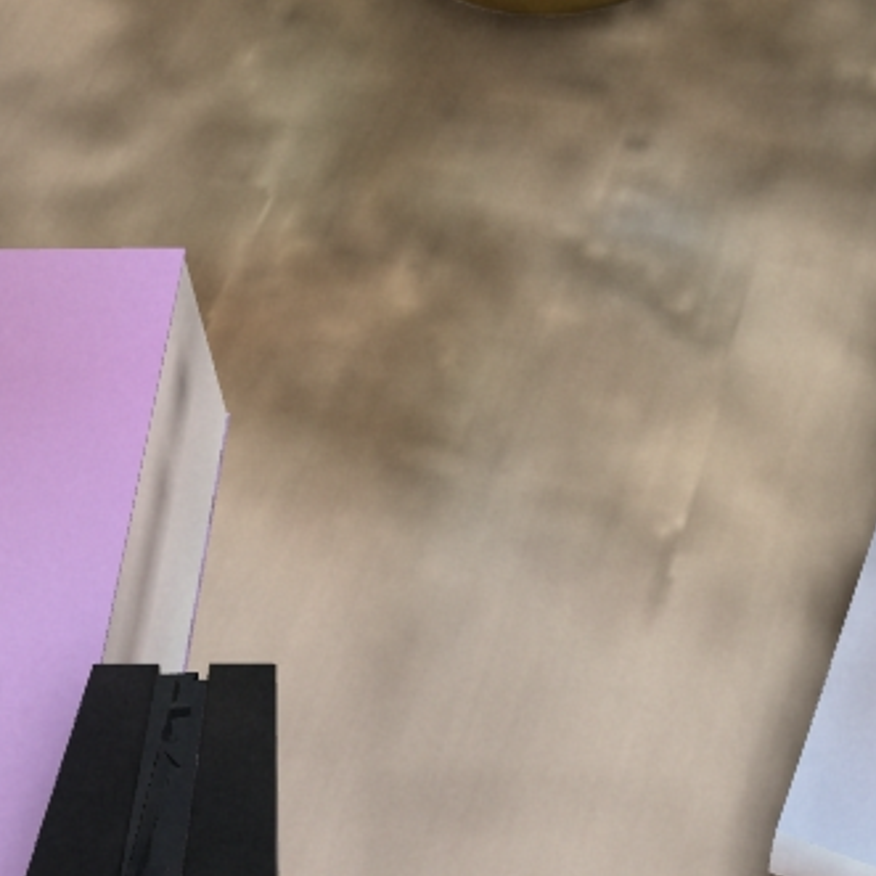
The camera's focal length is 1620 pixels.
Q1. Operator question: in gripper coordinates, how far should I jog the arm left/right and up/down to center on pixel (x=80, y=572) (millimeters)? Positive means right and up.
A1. (-12, 18)

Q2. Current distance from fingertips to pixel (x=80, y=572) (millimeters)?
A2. 25

